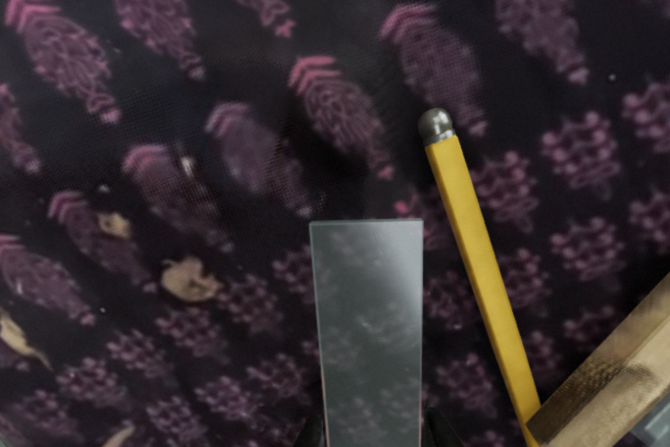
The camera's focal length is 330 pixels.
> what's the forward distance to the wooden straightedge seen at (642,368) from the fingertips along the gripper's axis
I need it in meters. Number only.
0.013
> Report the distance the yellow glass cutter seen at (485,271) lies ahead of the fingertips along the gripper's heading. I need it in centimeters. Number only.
2.9
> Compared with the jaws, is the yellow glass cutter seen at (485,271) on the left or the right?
right
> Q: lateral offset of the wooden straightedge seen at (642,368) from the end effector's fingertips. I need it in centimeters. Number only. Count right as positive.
8.2
